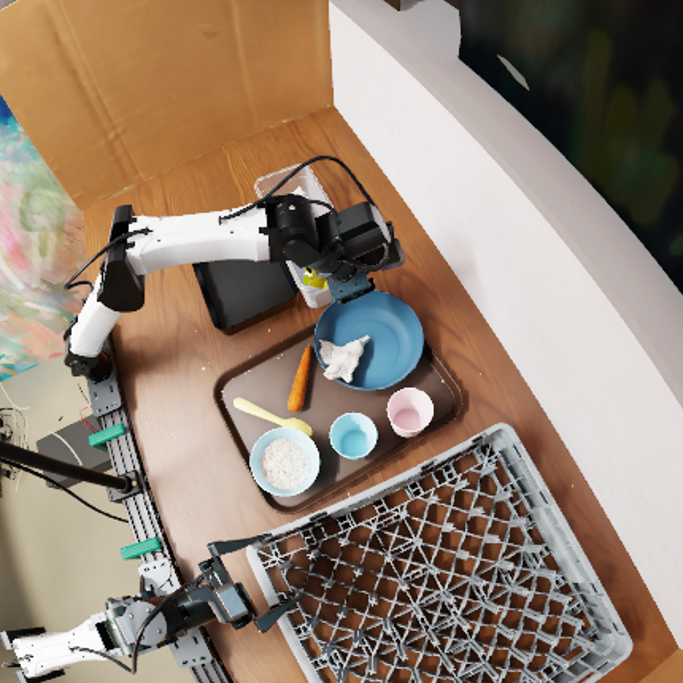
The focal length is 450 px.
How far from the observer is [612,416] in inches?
22.99

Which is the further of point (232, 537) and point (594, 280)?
point (232, 537)

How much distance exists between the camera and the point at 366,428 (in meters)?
0.767

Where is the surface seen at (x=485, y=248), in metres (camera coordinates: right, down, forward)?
(0.256, -0.163, 0.753)

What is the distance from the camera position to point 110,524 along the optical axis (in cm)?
145.2

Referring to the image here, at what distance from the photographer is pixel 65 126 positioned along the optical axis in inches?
32.76

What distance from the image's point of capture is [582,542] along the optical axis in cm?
68.3

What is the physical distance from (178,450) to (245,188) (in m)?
0.646

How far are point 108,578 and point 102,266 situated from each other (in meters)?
1.379

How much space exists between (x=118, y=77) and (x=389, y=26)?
61.9 centimetres

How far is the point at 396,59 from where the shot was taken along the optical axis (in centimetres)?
72.2

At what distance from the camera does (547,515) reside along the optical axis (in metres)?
0.659

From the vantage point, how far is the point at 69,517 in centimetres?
146.2

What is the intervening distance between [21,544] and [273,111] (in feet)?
6.257

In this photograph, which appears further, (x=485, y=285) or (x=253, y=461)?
(x=485, y=285)

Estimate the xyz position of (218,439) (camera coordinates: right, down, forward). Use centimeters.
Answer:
(-23.2, 18.6, 81.2)

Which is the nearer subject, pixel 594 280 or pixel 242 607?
pixel 242 607
